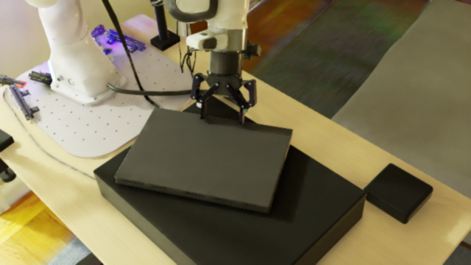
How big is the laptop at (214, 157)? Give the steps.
True size ≈ 34.2 cm
Opposite edges: (134, 142), (281, 171)
Size in pixels = √((281 − 134)² + (171 − 142)²) = 150 px
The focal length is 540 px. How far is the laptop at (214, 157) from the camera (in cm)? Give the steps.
Distance = focal length × true size ÷ size in pixels = 540 × 34.2 ÷ 150 = 123.1 cm
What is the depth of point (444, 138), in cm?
192.5
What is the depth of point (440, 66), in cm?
220.8
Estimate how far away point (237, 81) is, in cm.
120.3
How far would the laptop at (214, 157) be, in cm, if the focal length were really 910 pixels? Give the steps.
Distance = focal length × true size ÷ size in pixels = 910 × 34.2 ÷ 150 = 207.5 cm
